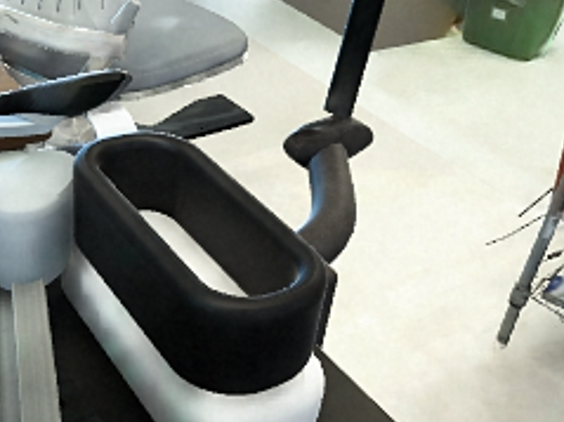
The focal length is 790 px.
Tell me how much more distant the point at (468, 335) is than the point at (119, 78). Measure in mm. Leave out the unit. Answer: 1219
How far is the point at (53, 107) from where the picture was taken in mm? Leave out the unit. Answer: 417
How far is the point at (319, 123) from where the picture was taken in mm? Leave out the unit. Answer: 616
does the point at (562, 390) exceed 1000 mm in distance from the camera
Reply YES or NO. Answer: YES
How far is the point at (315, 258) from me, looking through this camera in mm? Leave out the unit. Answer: 344
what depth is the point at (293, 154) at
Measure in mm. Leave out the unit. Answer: 594
